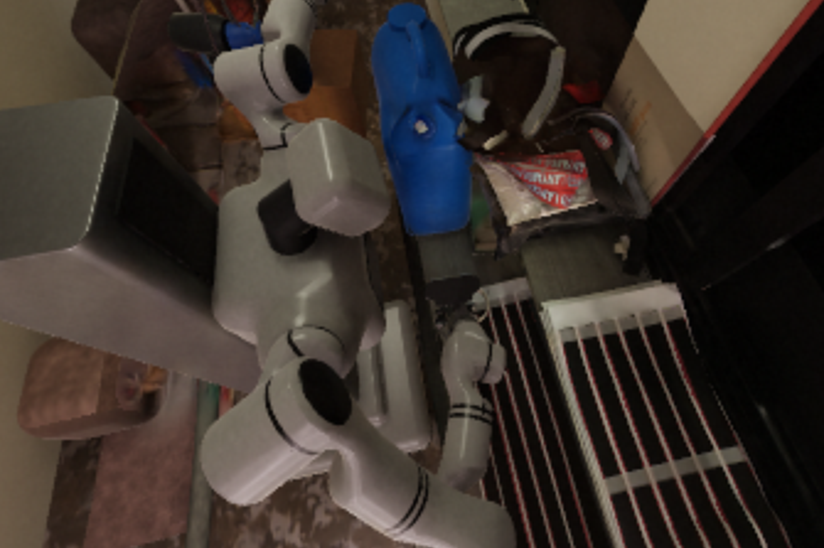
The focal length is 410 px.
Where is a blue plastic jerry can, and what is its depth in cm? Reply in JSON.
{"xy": [419, 84], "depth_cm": 70.8}
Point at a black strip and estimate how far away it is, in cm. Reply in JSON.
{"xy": [544, 546], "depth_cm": 76.0}
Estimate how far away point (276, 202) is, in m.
0.464
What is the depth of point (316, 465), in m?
1.265
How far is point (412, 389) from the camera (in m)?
1.365
